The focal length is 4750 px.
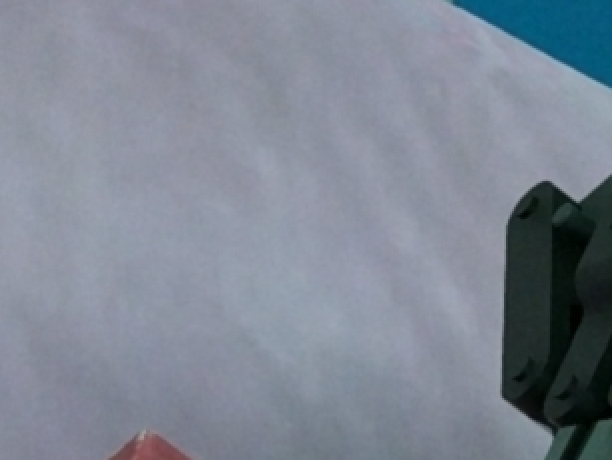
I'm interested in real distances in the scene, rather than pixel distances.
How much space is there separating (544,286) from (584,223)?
0.059 ft

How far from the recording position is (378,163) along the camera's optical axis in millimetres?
1079

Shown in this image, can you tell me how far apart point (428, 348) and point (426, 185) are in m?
0.049

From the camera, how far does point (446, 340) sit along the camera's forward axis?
1.061m

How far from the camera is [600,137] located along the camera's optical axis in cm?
114.6

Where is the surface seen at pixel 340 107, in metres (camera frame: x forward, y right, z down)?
(1.081, 0.008, -0.028)

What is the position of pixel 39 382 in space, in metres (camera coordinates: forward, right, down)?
(0.961, -0.054, 0.031)

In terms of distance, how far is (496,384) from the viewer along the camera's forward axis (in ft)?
3.492

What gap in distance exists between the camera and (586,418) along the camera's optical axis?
770mm

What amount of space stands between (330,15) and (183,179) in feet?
0.282

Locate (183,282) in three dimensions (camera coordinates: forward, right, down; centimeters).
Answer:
(101.0, -2.6, 1.1)

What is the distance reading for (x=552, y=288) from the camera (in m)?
0.804

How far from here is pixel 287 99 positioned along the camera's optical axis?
3.509 feet

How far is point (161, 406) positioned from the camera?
983 millimetres

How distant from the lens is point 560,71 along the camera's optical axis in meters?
1.150

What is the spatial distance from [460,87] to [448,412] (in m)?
0.102

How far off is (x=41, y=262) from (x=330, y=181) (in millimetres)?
103
